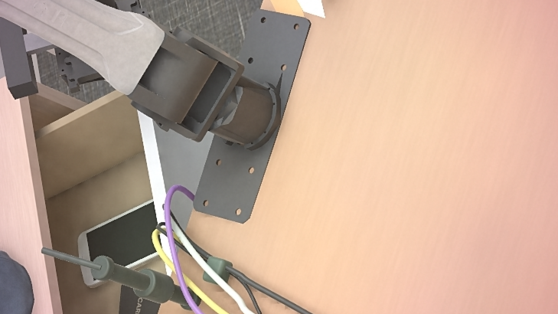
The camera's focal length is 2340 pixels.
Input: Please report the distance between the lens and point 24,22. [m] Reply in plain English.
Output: The distance from the camera to point 24,22 is 2.01 metres.
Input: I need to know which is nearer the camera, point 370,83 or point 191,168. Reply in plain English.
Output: Measured from the camera, the closer of point 370,83 and point 191,168 is point 370,83.
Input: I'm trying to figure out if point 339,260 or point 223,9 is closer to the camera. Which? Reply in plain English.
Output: When point 339,260 and point 223,9 are compared by distance to the camera, the closer is point 339,260.
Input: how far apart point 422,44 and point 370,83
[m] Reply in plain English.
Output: Measured in 3D, the distance from point 422,44 to point 370,83 is 0.06 metres.
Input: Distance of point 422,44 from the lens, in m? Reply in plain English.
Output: The image puts point 422,44 at a depth of 2.08 metres.
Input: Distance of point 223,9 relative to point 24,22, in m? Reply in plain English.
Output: The vector from point 24,22 to point 223,9 has a length of 1.25 metres.
